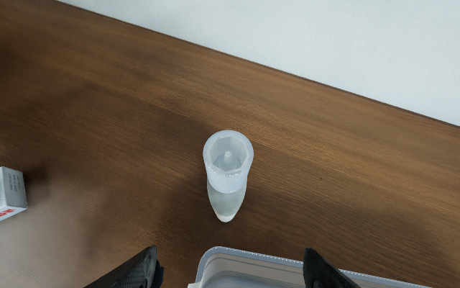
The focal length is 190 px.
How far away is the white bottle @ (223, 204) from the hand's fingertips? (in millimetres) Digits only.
55
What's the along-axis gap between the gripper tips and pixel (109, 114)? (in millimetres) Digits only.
209
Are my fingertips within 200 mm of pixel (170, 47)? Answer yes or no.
No.
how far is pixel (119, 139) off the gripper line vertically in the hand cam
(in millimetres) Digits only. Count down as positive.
-24
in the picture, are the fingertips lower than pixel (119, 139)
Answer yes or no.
Yes.
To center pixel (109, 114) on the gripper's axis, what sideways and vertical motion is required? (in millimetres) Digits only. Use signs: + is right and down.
(-180, -58)
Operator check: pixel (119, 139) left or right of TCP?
left
